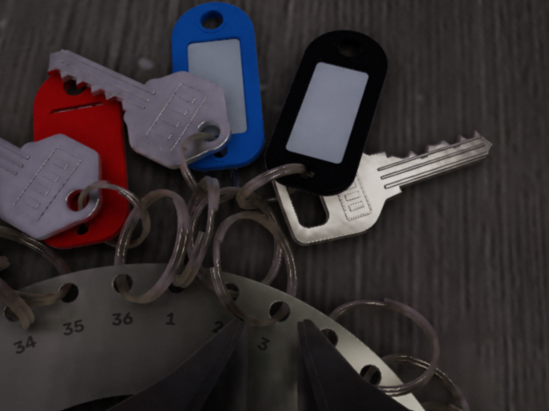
camera to the small ring at [261, 177] distance pls
Answer in mm. Return JSON. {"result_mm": 116}
Determine whether the black plastic key tag at [341, 92] or pixel [31, 381] is closer to the camera. Return JSON. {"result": "pixel [31, 381]"}
I'd like the distance from the camera to pixel [308, 245]. Answer in mm. Return JSON. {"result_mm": 131}
From where this photo was taken, how far away is pixel [453, 81] (mm)? Return JSON. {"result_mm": 143}
What is the distance between the camera and pixel [435, 39] (mm)? Return JSON. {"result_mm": 147}
